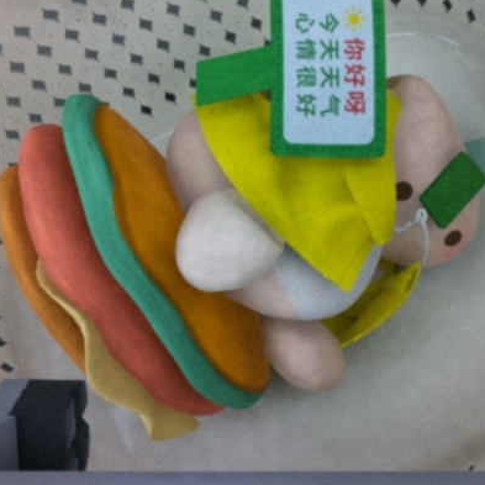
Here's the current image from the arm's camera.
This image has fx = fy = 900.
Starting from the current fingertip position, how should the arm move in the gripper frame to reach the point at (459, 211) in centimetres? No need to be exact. right: 6, up: 0, forward: 14
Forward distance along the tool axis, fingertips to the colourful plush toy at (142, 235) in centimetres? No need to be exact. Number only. 10
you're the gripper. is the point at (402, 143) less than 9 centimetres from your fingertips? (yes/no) No
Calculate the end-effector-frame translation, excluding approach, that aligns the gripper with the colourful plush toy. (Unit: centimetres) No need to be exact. left: 4, up: 1
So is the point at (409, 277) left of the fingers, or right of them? right
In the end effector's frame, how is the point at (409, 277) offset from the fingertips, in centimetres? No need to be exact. right: 4, down: 2, forward: 14
